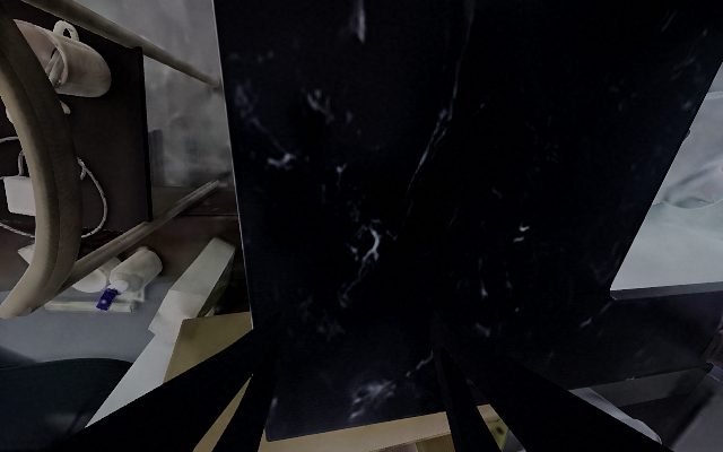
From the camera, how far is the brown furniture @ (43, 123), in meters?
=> It's 0.236 metres away.
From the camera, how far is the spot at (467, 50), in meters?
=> It's 0.124 metres away.
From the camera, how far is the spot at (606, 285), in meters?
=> It's 0.211 metres away.
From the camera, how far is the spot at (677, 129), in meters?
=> It's 0.166 metres away.
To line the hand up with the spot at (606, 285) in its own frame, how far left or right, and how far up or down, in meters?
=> You'd move 0.210 metres to the right and 0.045 metres down.
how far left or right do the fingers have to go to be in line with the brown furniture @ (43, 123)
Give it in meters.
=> From here, 0.300 metres to the left.
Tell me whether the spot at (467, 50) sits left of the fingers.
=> No.
